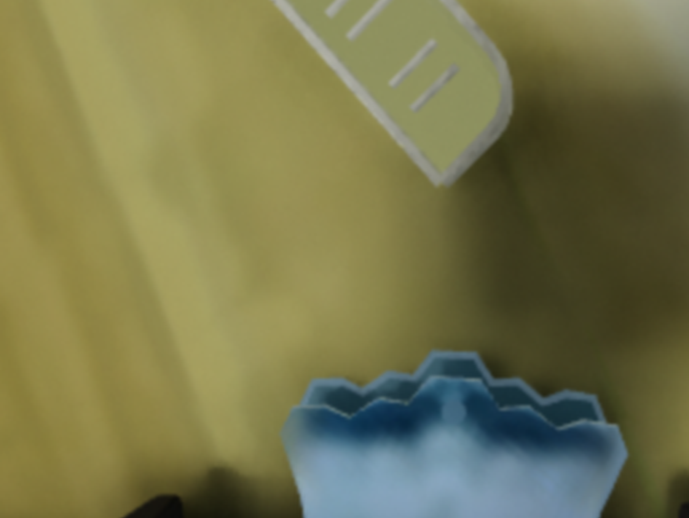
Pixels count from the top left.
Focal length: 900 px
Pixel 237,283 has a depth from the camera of 12.9 cm.
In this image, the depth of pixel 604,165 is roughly 12.3 cm.
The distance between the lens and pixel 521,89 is 12.5 cm.
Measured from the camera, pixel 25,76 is 13.3 cm away.
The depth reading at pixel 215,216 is 13.0 cm.
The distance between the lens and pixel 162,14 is 13.1 cm.
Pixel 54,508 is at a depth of 13.2 cm.
